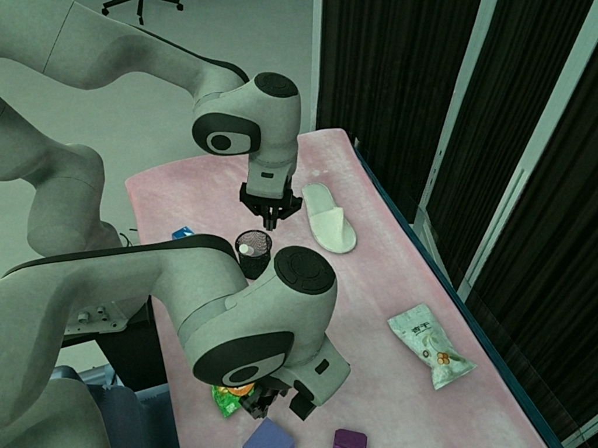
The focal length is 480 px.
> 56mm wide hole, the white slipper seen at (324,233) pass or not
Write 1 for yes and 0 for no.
0
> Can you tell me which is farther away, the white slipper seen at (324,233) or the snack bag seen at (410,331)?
The white slipper lies farther out.
